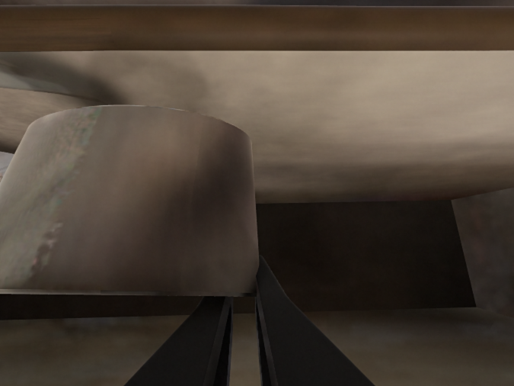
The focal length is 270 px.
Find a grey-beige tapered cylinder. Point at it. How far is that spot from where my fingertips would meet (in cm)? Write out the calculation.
Where the fingertips would meet: at (243, 270), depth ≈ 11.0 cm
Grey-beige tapered cylinder: at (75, 188), depth ≈ 6.4 cm
Ahead = object depth - fingertip depth = 6.4 - 11.0 = -4.6 cm
Right of the fingertips ≈ -3.9 cm
Down from the fingertips ≈ -3.9 cm
Distance = √(ahead² + right² + down²) = √((-4.6)² + (-3.9)² + (-3.9)²) = 7.2 cm
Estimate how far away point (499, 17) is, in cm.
11.6
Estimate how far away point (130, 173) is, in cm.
6.8
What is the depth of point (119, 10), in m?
0.112
